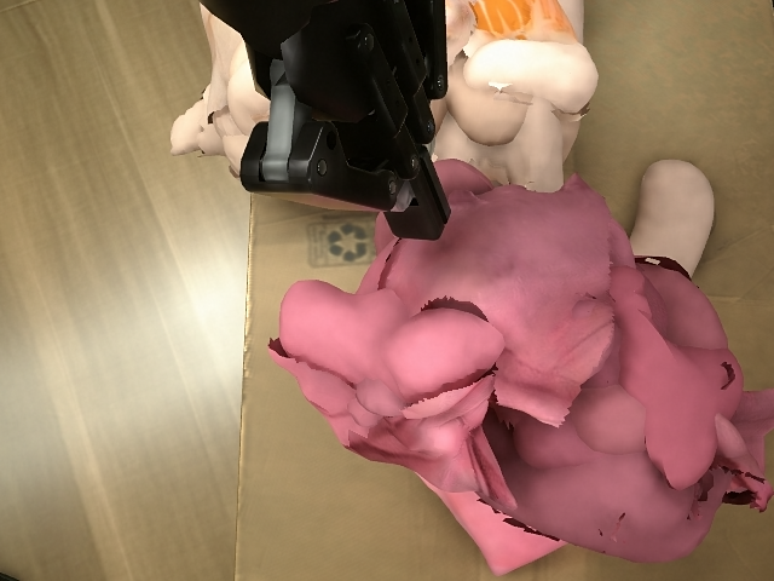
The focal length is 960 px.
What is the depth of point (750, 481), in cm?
37.6
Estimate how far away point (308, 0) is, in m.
0.271
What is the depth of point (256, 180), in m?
0.296
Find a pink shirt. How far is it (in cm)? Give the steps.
Position in the image: (538, 436)
Opposite edges: (427, 485), (680, 266)
Size in the image = sqrt((680 - 427)^2 + (485 - 266)^2) = 335 px
True size ≈ 14.7 cm
Depth = focal length * true size / size in the image = 960 * 14.7 / 335 = 42.1 cm
